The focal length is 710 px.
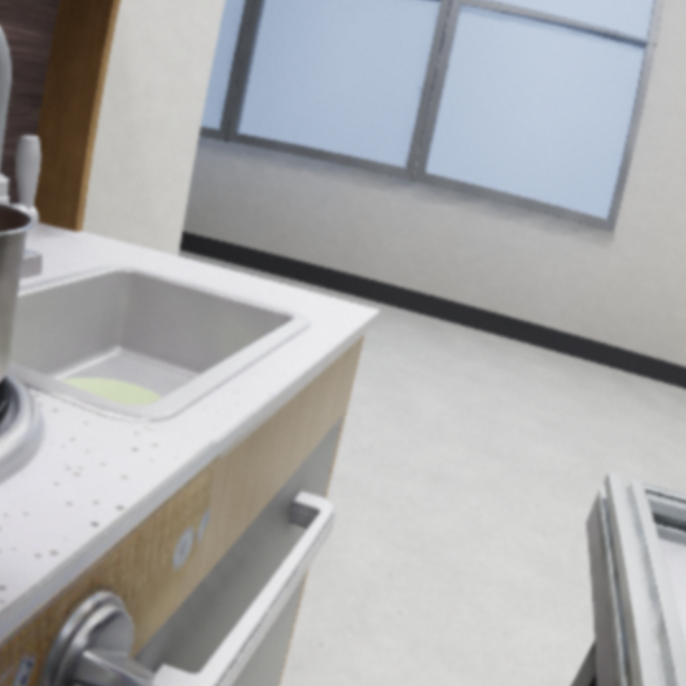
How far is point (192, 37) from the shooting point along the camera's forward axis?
1042 millimetres

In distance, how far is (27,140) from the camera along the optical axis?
0.456 metres

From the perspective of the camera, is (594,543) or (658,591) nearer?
(658,591)

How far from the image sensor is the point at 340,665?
995 mm

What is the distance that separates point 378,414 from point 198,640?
5.408 feet

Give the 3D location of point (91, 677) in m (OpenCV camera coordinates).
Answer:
(-0.083, 0.111, 0.206)

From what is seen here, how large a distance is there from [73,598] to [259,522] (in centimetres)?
22.2

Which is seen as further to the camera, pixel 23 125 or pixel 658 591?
pixel 23 125

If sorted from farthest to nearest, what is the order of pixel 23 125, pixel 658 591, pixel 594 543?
pixel 23 125
pixel 594 543
pixel 658 591

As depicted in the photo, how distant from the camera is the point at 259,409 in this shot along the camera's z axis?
1.129ft

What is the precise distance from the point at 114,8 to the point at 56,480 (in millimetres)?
514

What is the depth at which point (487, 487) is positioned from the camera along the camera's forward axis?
5.561 ft

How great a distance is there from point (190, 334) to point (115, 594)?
307 millimetres

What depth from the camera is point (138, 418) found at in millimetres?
299

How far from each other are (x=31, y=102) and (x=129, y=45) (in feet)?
1.083

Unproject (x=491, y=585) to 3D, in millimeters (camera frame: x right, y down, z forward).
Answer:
(287, 465, 1285)

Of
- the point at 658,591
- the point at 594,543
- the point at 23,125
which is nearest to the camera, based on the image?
the point at 658,591

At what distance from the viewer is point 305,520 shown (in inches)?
20.05

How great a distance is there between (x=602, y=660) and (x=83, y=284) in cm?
41.6

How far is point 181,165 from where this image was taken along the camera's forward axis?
3.749 ft

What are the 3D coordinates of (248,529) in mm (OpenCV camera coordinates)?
(-56, 112, 410)

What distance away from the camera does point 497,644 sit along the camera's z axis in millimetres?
1110
